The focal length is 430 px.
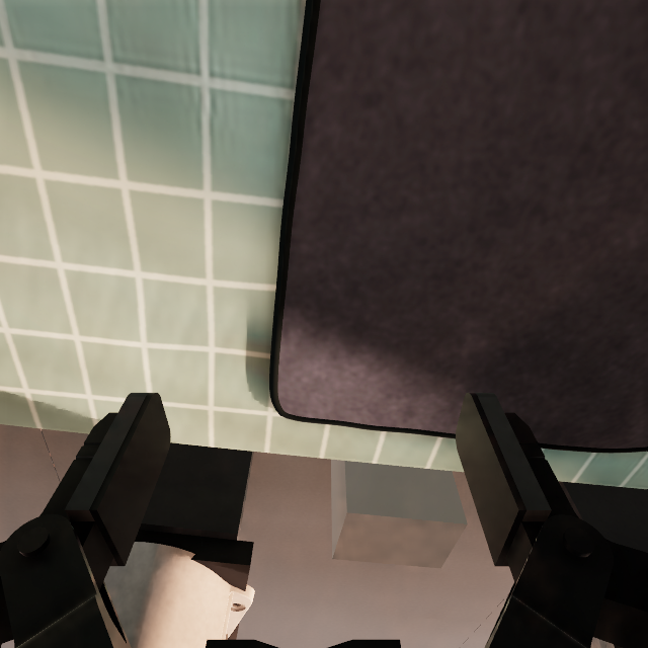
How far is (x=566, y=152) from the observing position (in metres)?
0.190

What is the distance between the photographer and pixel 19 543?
7.8cm

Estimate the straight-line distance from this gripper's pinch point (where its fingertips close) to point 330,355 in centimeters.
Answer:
12.6

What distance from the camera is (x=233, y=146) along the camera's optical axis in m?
0.193

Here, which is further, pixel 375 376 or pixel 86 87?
pixel 375 376

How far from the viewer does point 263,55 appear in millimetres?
174

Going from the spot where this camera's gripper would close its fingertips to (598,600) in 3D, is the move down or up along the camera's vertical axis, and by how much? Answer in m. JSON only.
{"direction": "down", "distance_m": 0.023}

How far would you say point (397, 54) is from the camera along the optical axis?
169mm

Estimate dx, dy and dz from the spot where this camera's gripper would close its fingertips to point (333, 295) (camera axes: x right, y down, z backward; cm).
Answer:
(0.9, -3.9, -10.3)

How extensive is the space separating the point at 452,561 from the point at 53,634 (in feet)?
6.283

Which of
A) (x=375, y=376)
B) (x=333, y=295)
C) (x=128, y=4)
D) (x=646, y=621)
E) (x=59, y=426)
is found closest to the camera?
(x=646, y=621)

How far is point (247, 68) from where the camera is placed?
17.7 centimetres

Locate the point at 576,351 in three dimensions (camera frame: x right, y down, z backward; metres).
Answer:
(0.149, 0.016, -0.251)

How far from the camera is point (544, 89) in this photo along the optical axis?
176mm

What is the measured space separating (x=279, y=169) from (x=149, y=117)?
6.0cm

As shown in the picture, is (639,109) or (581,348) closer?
(639,109)

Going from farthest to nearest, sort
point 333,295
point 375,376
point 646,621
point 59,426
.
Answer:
1. point 59,426
2. point 375,376
3. point 333,295
4. point 646,621

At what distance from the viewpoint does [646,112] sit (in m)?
0.181

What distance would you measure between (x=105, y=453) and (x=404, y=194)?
16.3 centimetres

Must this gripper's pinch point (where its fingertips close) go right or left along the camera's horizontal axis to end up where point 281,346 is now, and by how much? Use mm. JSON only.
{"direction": "left", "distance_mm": 21}

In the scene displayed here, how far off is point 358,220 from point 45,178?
15.0 cm

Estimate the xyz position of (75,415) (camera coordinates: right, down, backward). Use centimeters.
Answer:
(-16.9, 6.2, -28.9)

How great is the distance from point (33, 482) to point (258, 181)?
5.346 ft

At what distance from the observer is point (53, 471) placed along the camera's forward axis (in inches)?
54.06

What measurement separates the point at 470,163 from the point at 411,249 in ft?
0.155

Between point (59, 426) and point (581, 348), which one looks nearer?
point (581, 348)

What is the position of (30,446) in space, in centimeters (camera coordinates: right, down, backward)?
(-89.9, 37.4, -130.6)
